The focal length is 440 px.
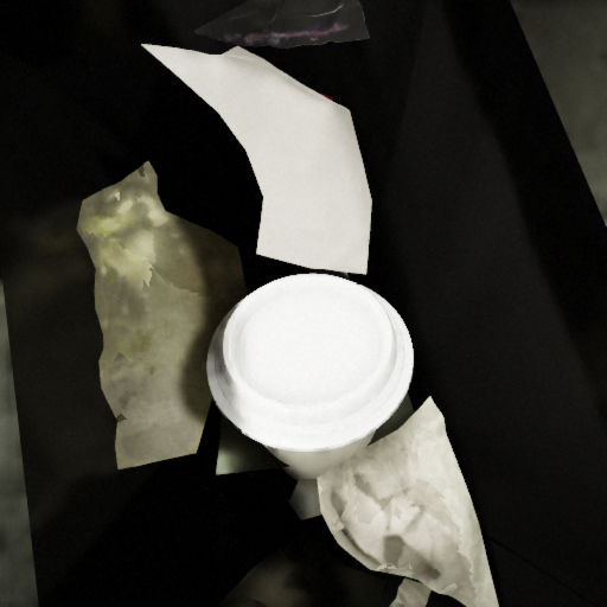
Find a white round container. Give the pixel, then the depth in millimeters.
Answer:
(328,344), 202 millimeters

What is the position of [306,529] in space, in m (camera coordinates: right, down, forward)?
(0.002, 0.183, 0.357)

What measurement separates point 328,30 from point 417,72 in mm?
102

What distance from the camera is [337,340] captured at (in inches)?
7.99

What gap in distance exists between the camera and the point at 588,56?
10.3cm

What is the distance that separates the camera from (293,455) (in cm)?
20.6

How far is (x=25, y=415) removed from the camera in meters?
0.167

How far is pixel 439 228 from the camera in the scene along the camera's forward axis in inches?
12.35

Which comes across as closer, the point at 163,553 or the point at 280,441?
the point at 280,441

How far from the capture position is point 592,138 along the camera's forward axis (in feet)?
0.354

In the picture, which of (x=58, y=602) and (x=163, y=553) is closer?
(x=58, y=602)

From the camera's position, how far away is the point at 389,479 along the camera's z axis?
200mm

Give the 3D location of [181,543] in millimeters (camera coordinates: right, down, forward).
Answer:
(-71, 141, 258)

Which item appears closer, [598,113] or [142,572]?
[598,113]

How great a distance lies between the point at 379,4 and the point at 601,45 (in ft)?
0.673

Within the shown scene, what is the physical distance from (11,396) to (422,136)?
288 mm

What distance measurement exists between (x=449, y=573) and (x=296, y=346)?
0.395 feet

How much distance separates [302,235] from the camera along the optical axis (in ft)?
0.702
